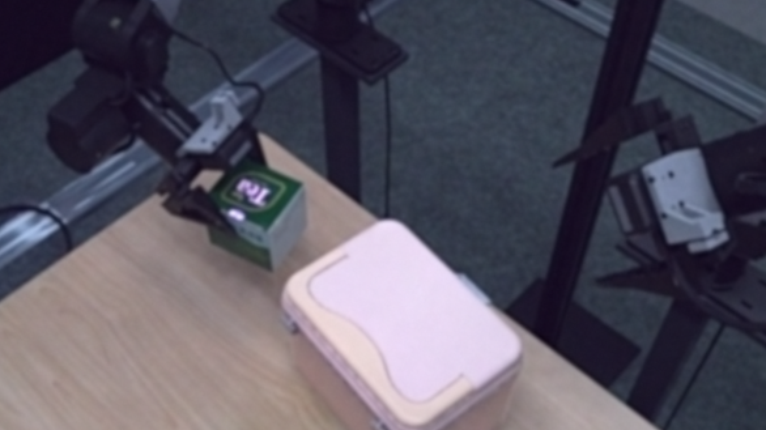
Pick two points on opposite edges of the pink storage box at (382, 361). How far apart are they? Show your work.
Real span ~ 20.5 cm
Edges: (328, 407), (474, 285)
Apparent span = sqrt((474 - 328)**2 + (407 - 285)**2) = 190 px
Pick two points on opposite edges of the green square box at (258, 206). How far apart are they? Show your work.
Real span ~ 10.4 cm
Edges: (235, 256), (275, 171)
Apparent span = sqrt((275 - 235)**2 + (256 - 171)**2) = 94 px
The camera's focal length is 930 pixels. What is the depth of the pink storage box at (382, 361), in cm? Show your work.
Distance = focal length * real span / apparent span = 930 * 20.5 / 190 = 100.3 cm
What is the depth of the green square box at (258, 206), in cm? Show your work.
Distance = focal length * real span / apparent span = 930 * 10.4 / 94 = 102.9 cm
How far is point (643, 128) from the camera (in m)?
0.655
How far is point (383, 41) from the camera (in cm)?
134.5
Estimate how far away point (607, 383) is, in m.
1.682
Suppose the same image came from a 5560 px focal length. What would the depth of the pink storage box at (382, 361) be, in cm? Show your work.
Distance = focal length * real span / apparent span = 5560 * 20.5 / 190 = 599.9 cm
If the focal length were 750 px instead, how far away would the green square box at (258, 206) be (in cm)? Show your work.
Distance = focal length * real span / apparent span = 750 * 10.4 / 94 = 83.0 cm
